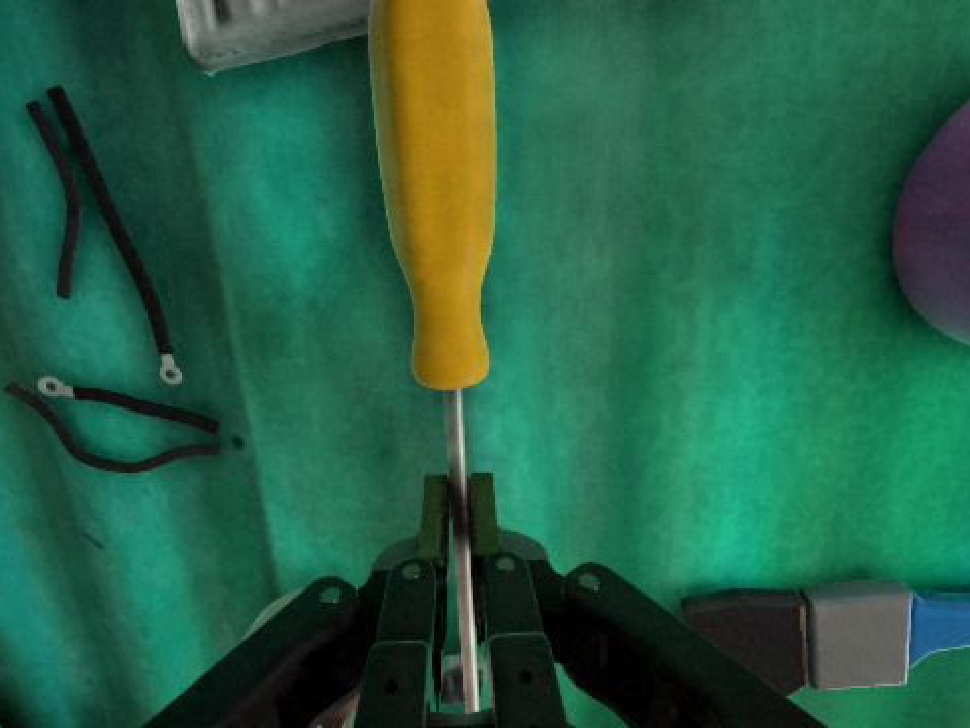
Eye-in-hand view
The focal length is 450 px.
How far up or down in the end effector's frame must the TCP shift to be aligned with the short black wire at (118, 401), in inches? up 0.7 inches
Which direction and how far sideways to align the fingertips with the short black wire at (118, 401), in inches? left 5.8 inches
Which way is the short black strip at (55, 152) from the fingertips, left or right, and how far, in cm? left 15.0 centimeters
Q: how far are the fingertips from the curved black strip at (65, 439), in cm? 18.5 centimeters
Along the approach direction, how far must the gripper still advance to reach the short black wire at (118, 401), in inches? 1.9 inches
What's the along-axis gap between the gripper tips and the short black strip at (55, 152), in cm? 5.7 centimeters
